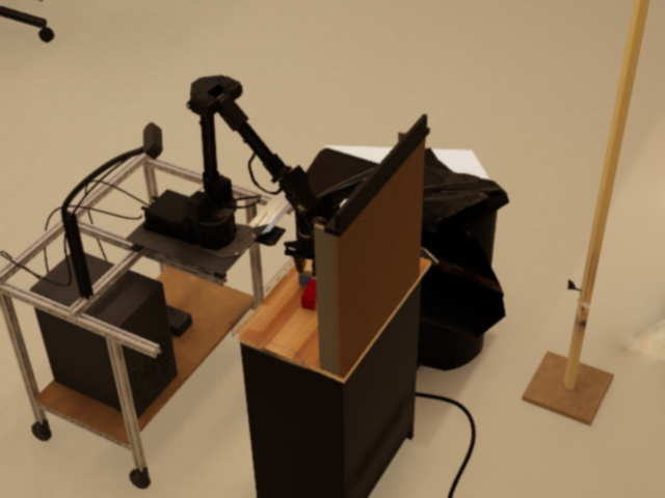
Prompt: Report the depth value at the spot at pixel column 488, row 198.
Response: 247 cm

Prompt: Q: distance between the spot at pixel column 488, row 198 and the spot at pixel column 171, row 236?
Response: 75 cm

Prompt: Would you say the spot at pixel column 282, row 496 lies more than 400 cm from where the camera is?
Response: no

